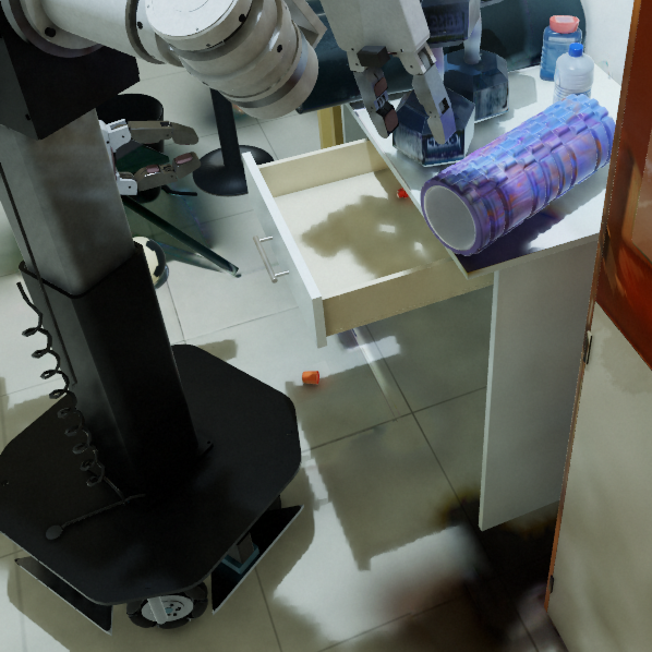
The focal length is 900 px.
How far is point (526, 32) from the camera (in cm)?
177.2
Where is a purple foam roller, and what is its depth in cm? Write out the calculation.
Location: (541, 164)
Opposite edges: (431, 230), (609, 112)
Size in the image = √((609 − 431)² + (230 − 112)²) = 214 px
True size ≈ 35.7 cm
Depth = focal length × true size ÷ size in the image = 900 × 35.7 ÷ 214 = 150.1 cm
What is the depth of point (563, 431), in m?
1.779
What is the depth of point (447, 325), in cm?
234.8
